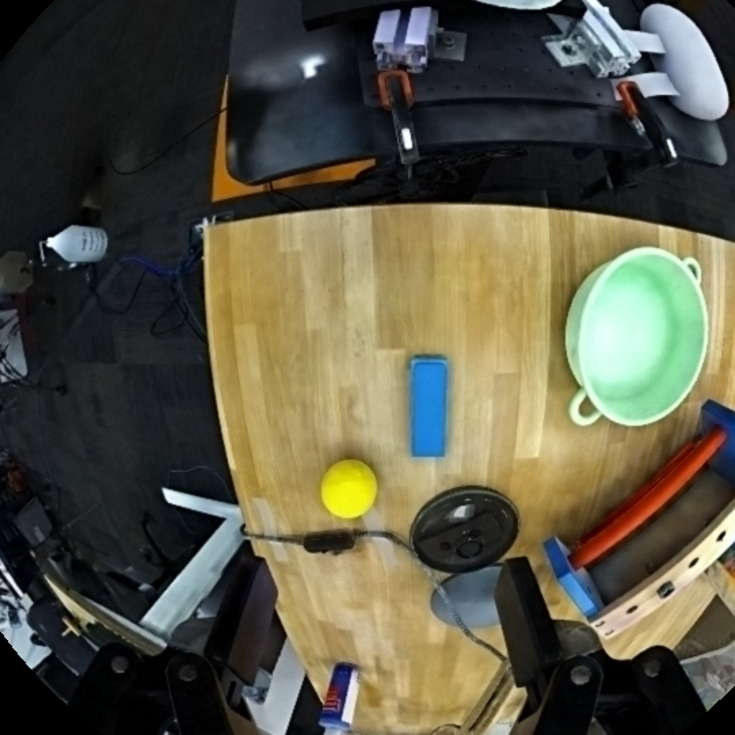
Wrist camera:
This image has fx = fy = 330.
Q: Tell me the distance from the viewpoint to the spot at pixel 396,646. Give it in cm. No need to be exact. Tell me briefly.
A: Maybe 41 centimeters.
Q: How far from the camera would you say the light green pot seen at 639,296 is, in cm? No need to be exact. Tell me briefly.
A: Maybe 24 centimeters.
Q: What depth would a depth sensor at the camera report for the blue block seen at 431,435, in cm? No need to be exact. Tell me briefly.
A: Estimated at 30 centimeters.
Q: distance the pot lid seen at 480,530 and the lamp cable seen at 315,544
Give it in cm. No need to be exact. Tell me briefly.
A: I get 19 centimeters.
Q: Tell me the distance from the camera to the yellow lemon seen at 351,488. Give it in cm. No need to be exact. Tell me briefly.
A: 28 centimeters, roughly.
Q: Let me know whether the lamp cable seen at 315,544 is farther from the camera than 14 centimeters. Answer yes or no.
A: Yes
